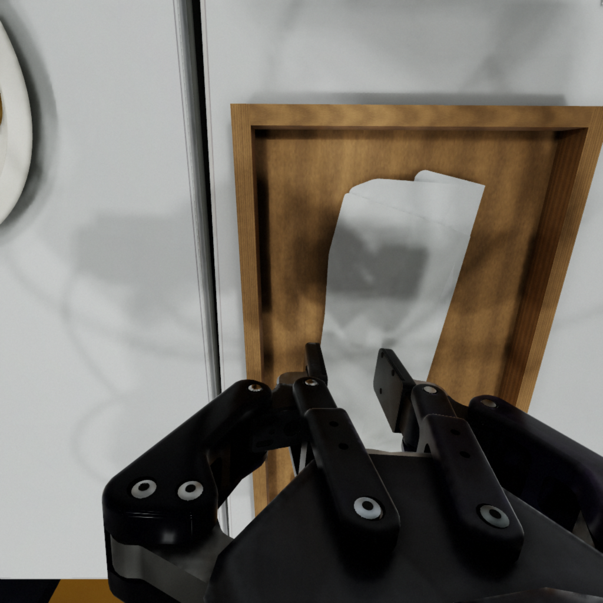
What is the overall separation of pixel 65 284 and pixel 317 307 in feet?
0.460

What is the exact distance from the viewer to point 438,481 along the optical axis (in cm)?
8.8

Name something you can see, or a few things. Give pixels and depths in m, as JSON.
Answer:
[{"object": "wooden tray wall", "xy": [541, 285], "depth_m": 0.182}]

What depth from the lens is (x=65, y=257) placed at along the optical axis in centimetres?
19.3

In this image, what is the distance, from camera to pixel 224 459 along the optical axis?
99 millimetres

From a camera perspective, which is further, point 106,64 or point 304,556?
point 106,64

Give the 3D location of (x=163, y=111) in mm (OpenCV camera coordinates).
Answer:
(-65, -90, 169)

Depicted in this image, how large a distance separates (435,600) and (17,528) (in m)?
0.331

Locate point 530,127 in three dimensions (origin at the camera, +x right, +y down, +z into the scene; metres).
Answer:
(0.099, -0.075, 0.154)

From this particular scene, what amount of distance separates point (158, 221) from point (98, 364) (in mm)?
98

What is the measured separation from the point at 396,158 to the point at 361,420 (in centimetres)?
14.4

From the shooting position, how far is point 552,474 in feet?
0.329

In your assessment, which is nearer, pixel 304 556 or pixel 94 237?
pixel 304 556

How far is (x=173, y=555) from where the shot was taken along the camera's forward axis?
2.76 inches

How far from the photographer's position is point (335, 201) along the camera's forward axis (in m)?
0.177

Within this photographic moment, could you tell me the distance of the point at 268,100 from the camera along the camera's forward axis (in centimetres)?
16.8

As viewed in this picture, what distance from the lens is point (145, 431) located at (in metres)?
0.235
